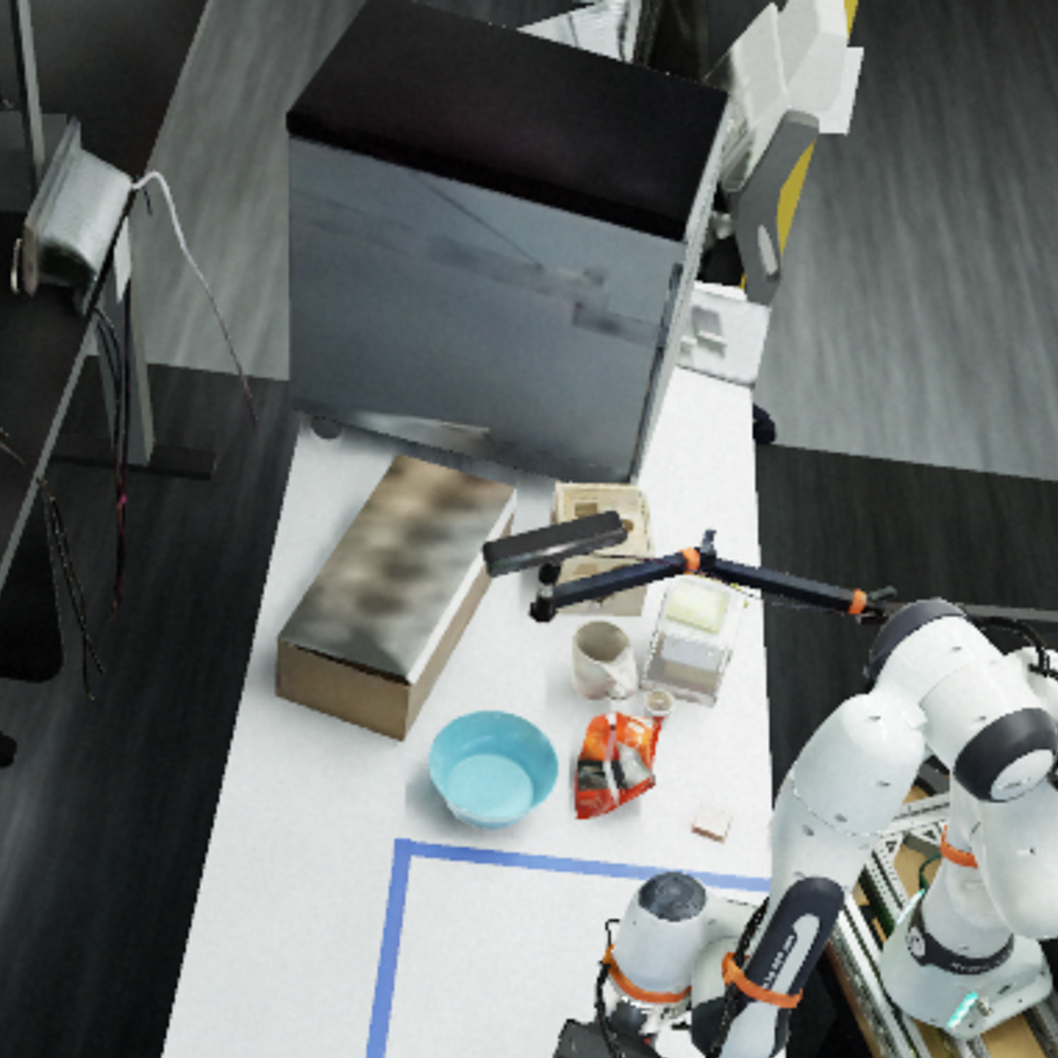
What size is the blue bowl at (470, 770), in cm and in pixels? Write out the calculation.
Physical size: about 16.6 cm
Edges: (448, 722), (534, 807)
Apparent size = sqrt((534 - 448)^2 + (807 - 722)^2) = 121 px
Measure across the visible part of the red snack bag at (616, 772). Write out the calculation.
Physical size: about 13.7 cm
Edges: (610, 810), (626, 714)
Apparent size = sqrt((626 - 610)^2 + (810 - 714)^2) = 97 px
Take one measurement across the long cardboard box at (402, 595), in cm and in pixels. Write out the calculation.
Physical size: about 22.2 cm
Edges: (330, 555), (465, 630)
Apparent size = sqrt((465 - 330)^2 + (630 - 555)^2) = 154 px
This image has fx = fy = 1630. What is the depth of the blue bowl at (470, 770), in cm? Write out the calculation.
Distance from the camera = focal length * physical size / apparent size = 1630 * 16.6 / 121 = 223.6 cm
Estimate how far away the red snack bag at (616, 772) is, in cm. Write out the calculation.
Distance from the camera = focal length * physical size / apparent size = 1630 * 13.7 / 97 = 230.2 cm
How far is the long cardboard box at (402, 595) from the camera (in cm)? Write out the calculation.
Distance from the camera = focal length * physical size / apparent size = 1630 * 22.2 / 154 = 235.0 cm
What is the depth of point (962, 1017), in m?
2.03
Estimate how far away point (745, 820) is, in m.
2.30
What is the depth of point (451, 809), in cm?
220.9
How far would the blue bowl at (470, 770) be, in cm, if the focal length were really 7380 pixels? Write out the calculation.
Distance from the camera = focal length * physical size / apparent size = 7380 * 16.6 / 121 = 1012.5 cm
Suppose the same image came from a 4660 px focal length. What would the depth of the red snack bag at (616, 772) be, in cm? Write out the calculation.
Distance from the camera = focal length * physical size / apparent size = 4660 * 13.7 / 97 = 658.2 cm
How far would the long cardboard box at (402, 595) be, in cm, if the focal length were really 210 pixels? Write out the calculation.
Distance from the camera = focal length * physical size / apparent size = 210 * 22.2 / 154 = 30.3 cm
